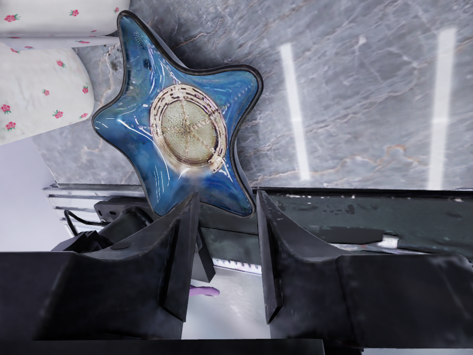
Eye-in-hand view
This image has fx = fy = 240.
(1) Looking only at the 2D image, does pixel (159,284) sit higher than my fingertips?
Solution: no
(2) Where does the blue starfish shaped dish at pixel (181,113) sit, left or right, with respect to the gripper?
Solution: left
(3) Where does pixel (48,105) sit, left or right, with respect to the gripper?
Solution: left
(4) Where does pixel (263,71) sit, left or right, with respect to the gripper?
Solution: right
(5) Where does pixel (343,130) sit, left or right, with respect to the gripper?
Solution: right
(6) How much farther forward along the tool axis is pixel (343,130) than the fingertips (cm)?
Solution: 7.7 cm
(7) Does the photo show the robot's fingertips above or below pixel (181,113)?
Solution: below
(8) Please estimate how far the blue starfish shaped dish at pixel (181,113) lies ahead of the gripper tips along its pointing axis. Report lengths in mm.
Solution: 133 mm
